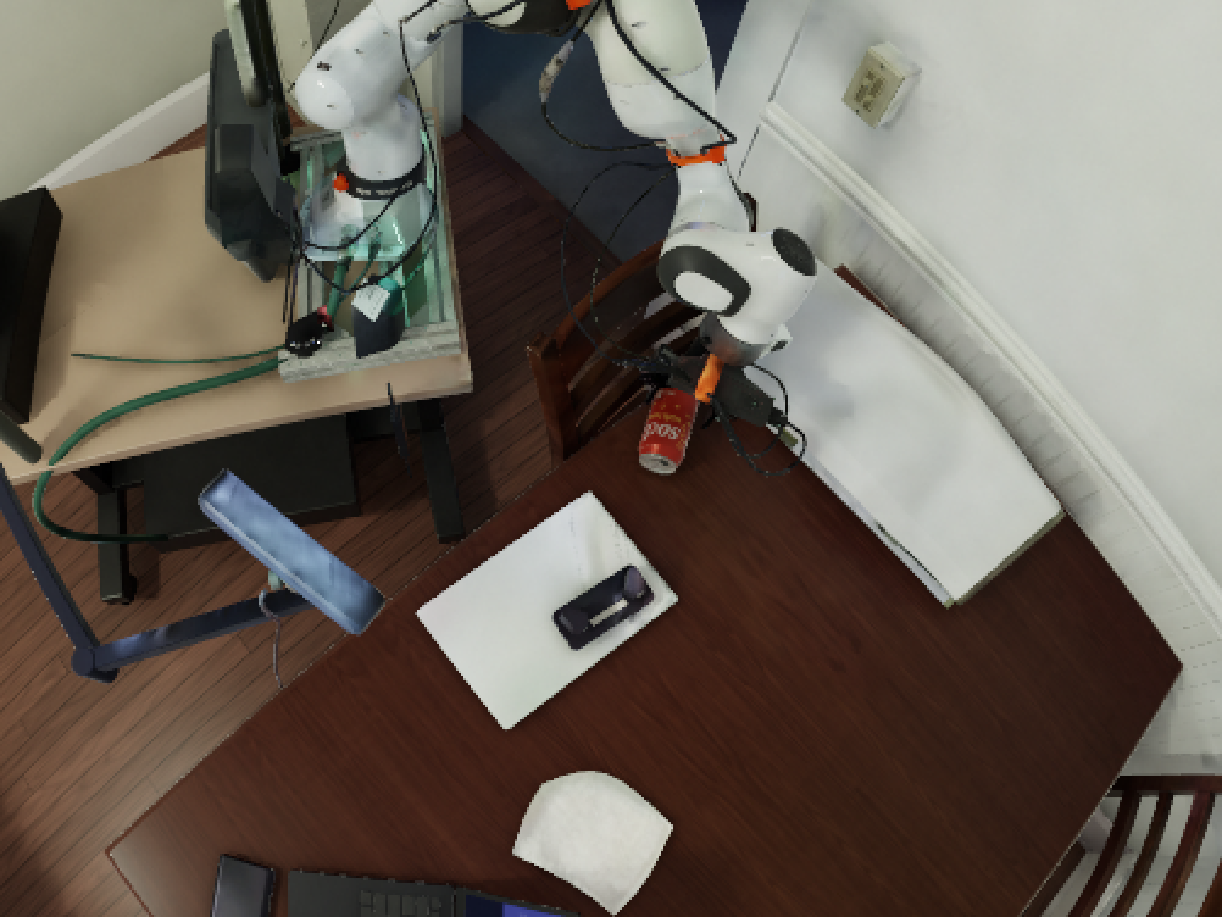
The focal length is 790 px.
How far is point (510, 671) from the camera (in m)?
1.016
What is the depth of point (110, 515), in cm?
152.2
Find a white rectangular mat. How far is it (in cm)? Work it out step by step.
Location: (503, 662)
Edges: (458, 672), (631, 543)
Span in the image = sqrt((631 - 458)^2 + (672 - 543)^2) = 216 px
True span: about 29.7 cm
Depth = focal length * true span / span in the image = 790 * 29.7 / 216 = 108.6 cm
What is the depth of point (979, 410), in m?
1.065
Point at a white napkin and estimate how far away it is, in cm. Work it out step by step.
Location: (562, 825)
Edges: (534, 797), (650, 868)
Span in the image = sqrt((650 - 534)^2 + (868 - 797)^2) = 136 px
True span: about 18.0 cm
Depth = focal length * true span / span in the image = 790 * 18.0 / 136 = 104.6 cm
